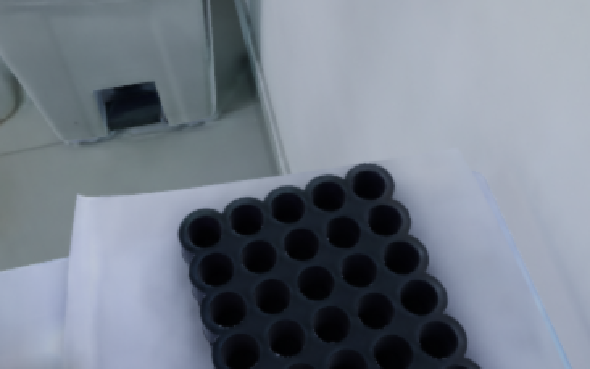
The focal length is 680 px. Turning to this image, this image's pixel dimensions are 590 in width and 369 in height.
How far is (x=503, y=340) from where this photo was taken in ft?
0.914

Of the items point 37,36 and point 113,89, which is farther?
point 113,89

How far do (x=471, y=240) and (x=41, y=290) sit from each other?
19.0 centimetres

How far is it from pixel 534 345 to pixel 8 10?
881 millimetres

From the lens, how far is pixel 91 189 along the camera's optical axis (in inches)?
48.47

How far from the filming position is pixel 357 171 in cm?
29.2

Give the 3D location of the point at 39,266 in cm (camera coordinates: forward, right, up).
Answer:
(29.4, -11.3, -3.6)

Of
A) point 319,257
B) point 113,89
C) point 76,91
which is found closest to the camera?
point 319,257

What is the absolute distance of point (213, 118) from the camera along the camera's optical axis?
131.6 centimetres

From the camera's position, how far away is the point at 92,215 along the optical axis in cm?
29.6

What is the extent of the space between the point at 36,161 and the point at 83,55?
0.307 meters

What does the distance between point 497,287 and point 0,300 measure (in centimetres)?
21.3

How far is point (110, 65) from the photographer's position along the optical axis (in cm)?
108.5

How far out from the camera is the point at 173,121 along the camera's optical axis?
126.9 cm

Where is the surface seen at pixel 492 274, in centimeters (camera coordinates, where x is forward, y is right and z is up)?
(29.4, 8.5, -3.9)

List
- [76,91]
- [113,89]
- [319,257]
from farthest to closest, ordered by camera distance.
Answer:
[113,89] > [76,91] > [319,257]

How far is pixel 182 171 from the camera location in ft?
4.108

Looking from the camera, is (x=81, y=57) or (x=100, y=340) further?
(x=81, y=57)

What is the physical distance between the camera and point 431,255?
11.76 inches

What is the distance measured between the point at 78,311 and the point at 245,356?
0.073 meters

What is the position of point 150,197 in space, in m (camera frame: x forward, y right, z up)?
(0.311, -0.067, -0.006)

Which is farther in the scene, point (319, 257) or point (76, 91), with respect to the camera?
point (76, 91)

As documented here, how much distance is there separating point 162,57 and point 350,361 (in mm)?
907
